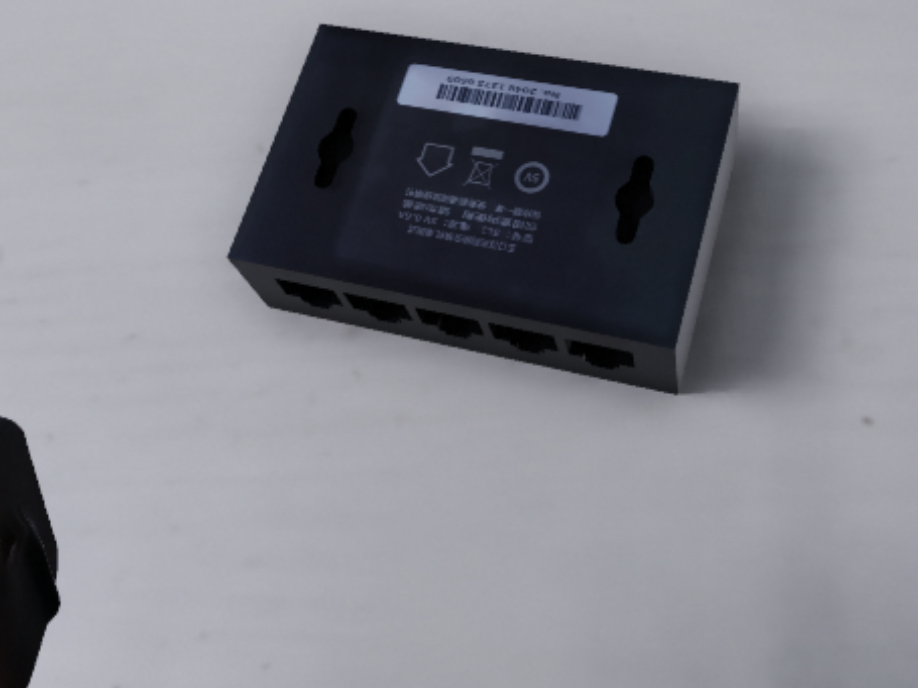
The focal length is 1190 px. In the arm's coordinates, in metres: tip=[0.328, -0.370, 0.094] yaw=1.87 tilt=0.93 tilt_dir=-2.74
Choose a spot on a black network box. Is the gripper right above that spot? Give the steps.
Black network box: pixel (376, 144)
Where the gripper would land: (583, 585)
Gap right in the picture ≈ -0.028 m
Gap up in the picture ≈ 0.079 m
Picture right, in the arm's axes = (cos(yaw), sin(yaw)) = (cos(1.87), sin(1.87)) = (-0.295, 0.956)
Picture up, in the arm's axes = (-sin(yaw), cos(yaw)) = (-0.956, -0.295)
Move = gap right × picture right + gap up × picture up = -0.028 × (-0.295, 0.956) + 0.079 × (-0.956, -0.295) = (-0.067, -0.050) m
New position = tip + move = (0.328, -0.370) + (-0.067, -0.050) = (0.261, -0.420) m
Length of the move = √((-0.067)² + (-0.050)²) = 0.084 m
Lined up (within 0.02 m)? 0.084 ≥ 0.02, so no
